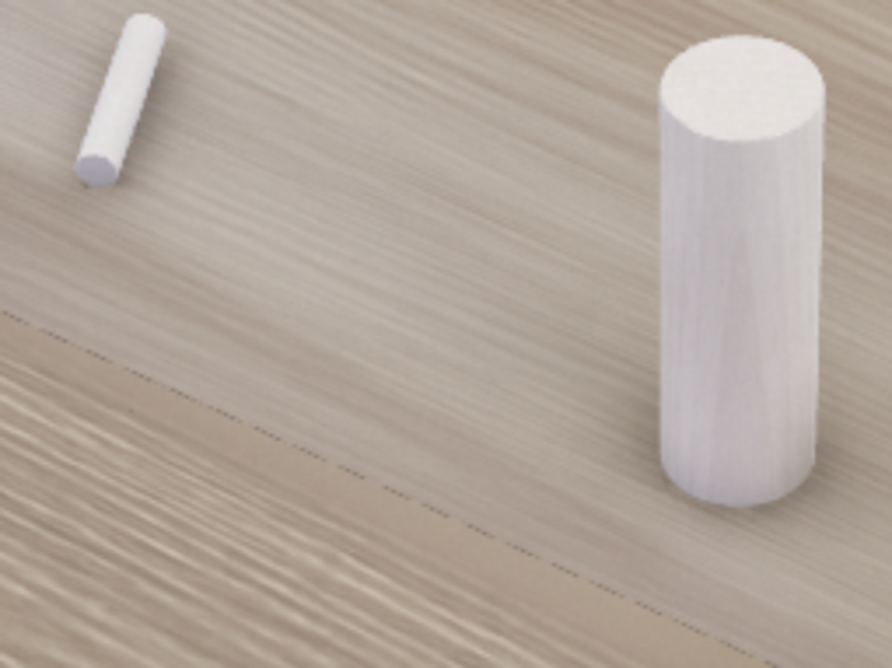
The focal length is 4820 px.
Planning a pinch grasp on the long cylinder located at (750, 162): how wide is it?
2.9 centimeters
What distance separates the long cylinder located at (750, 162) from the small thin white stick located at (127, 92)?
18.8 centimeters
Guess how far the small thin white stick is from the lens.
100.3 centimeters
